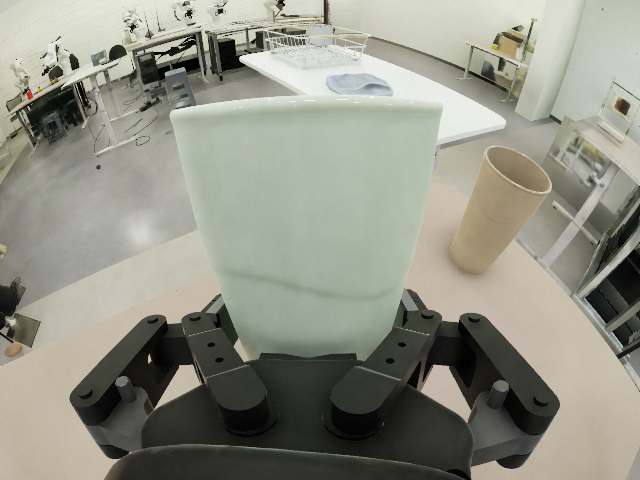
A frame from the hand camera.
The brown cup at (x=503, y=177) is how far from the camera? The brown cup at (x=503, y=177) appears at a camera distance of 23.9 cm.
The dish rack at (x=320, y=31) is how far from the camera? The dish rack at (x=320, y=31) appears at a camera distance of 109.0 cm.
The spot at (x=370, y=79) is how far from the camera? The spot at (x=370, y=79) appears at a camera distance of 84.8 cm.
